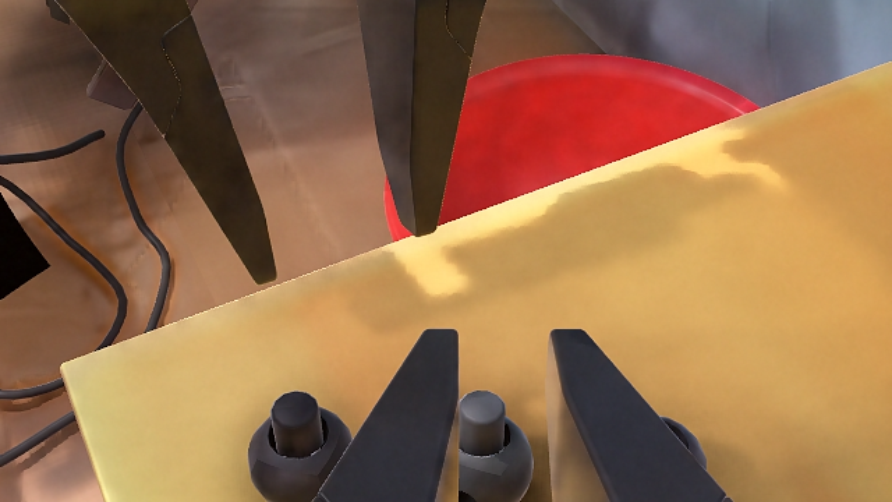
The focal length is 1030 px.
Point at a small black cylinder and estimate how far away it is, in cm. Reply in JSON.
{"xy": [305, 431], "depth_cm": 16.1}
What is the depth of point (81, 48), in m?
1.112
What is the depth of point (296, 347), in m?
0.201
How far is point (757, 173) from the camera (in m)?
0.237
